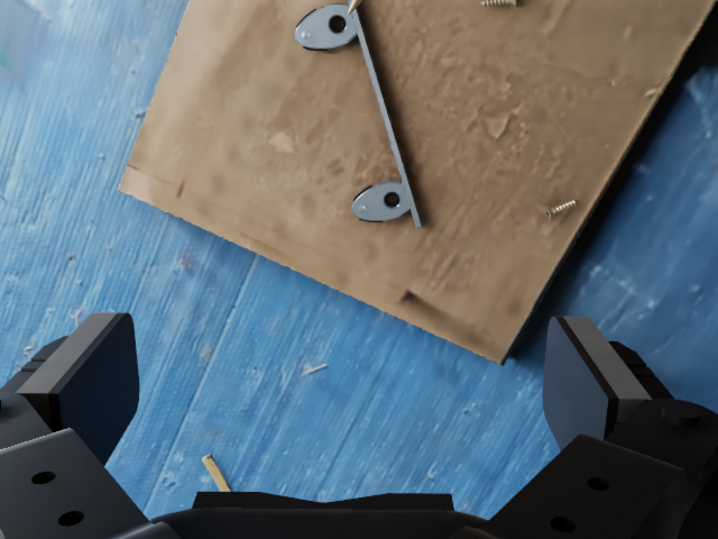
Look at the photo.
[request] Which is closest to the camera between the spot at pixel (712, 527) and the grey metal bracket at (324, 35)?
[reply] The spot at pixel (712, 527).
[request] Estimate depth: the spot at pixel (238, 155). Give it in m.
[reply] ~0.409 m.
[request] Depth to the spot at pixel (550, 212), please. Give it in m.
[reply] ~0.407 m.
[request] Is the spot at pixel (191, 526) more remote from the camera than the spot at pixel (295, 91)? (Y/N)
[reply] N.
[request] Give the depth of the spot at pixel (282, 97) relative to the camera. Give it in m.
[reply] ~0.399 m.
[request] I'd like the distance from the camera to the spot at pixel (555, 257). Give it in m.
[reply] ~0.421 m.
